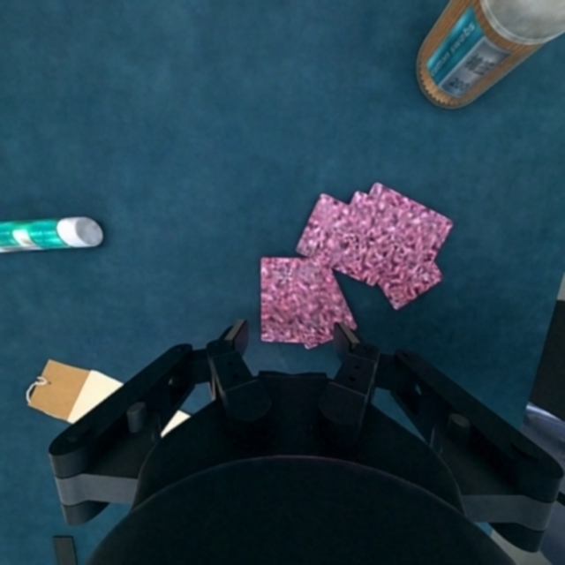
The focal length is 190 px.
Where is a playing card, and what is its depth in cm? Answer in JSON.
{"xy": [287, 302], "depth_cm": 18.7}
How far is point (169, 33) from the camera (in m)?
0.158
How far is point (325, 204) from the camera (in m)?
0.169
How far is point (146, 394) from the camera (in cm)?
7.0
